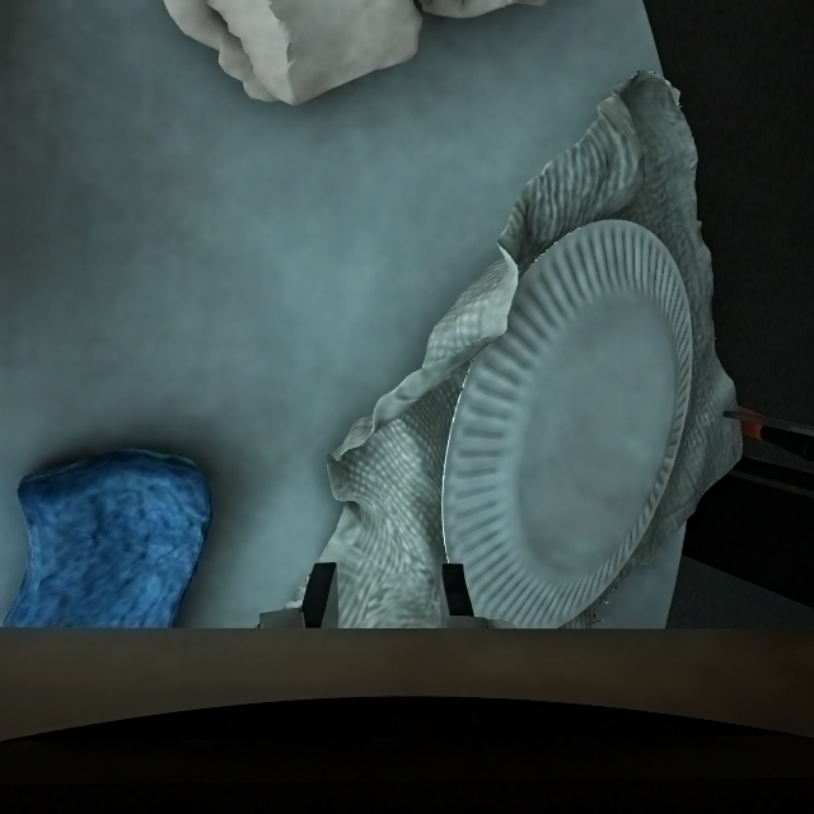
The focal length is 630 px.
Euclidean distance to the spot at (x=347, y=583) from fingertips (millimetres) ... 108
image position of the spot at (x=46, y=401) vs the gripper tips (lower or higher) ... higher
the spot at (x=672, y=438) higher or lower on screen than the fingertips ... higher
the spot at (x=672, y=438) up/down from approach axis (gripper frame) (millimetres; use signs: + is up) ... -18
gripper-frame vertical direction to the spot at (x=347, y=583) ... down
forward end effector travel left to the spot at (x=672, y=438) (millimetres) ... 208
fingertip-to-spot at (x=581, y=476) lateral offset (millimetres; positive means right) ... 97
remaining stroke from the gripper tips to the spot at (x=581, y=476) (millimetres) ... 129
